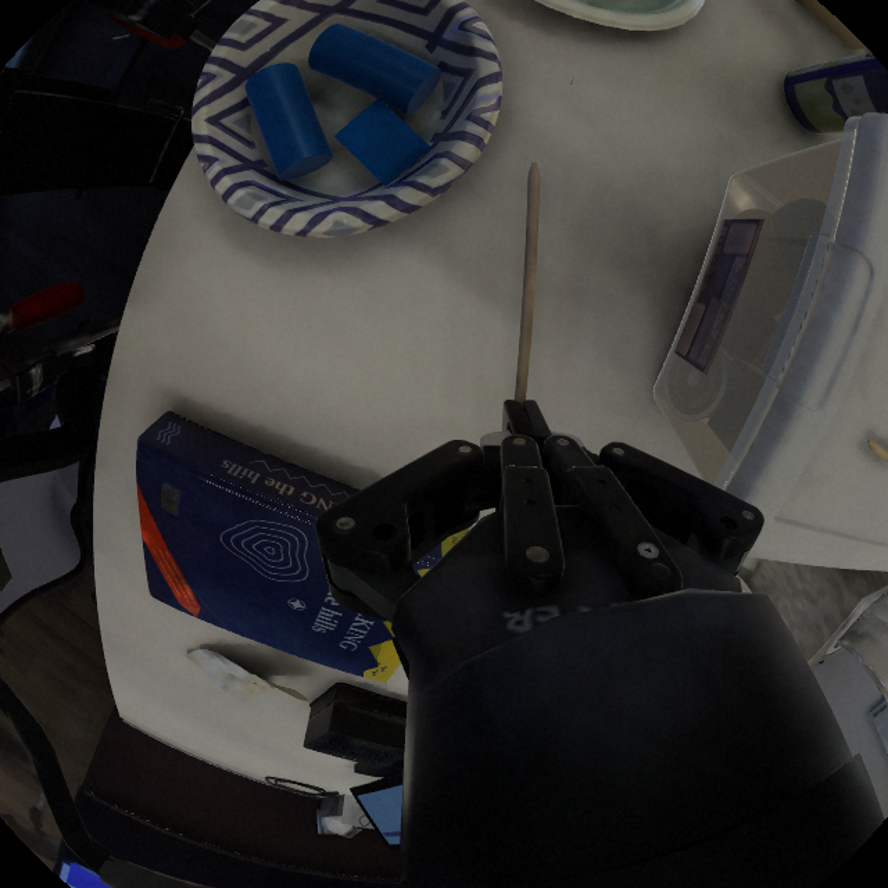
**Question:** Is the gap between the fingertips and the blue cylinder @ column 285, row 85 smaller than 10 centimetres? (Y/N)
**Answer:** N

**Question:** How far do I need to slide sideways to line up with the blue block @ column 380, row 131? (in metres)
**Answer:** left 0.062

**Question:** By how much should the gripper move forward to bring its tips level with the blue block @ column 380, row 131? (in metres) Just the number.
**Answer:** 0.043

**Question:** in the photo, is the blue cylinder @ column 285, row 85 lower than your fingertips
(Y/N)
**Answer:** N

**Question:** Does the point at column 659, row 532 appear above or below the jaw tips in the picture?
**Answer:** below

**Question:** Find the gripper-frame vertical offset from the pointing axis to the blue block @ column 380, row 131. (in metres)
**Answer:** up 0.133

